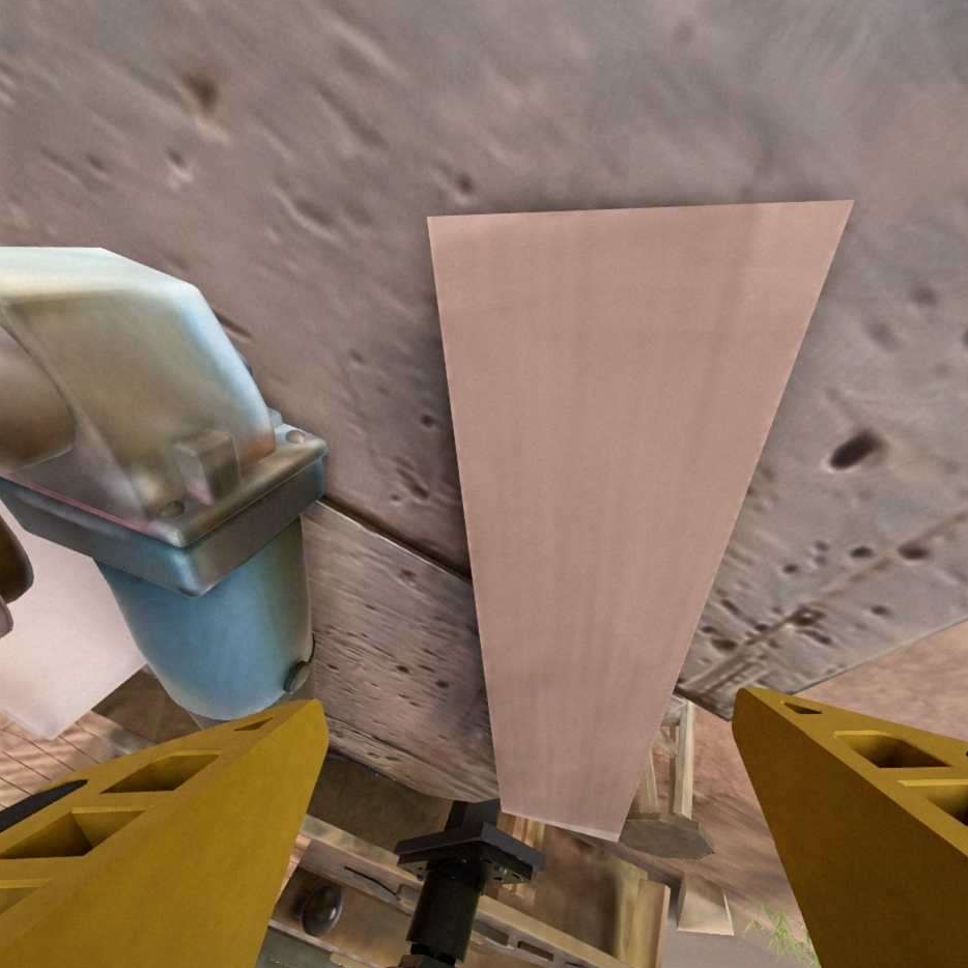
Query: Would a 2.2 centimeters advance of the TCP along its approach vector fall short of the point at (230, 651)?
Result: yes
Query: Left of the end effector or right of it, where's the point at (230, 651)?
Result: left
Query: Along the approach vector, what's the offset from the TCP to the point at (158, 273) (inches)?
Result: 1.5
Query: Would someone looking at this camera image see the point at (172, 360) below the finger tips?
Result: no
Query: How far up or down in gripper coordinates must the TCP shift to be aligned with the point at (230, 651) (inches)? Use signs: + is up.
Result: -1.0
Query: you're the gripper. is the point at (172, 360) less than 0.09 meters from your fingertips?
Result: no
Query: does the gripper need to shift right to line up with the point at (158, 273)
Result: no
